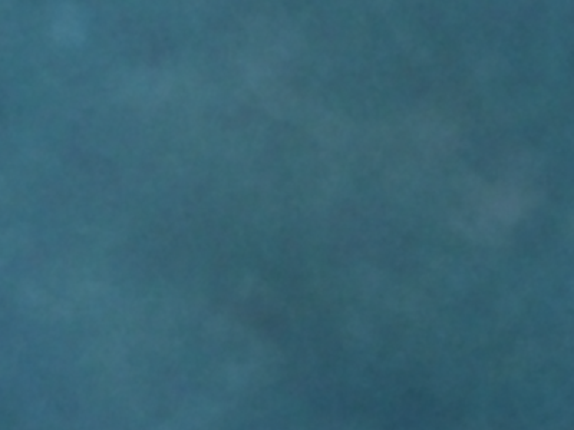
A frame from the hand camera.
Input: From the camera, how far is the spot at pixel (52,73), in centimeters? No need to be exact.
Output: That's 27 cm.
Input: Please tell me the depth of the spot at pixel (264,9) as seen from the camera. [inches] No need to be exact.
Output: It's roughly 10 in from the lens.
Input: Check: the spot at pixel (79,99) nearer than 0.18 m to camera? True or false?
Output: False
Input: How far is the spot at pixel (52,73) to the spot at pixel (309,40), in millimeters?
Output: The distance is about 58 mm.
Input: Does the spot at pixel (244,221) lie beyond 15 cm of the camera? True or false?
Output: True
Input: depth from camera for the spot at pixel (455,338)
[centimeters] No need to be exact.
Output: Estimated at 28 cm.
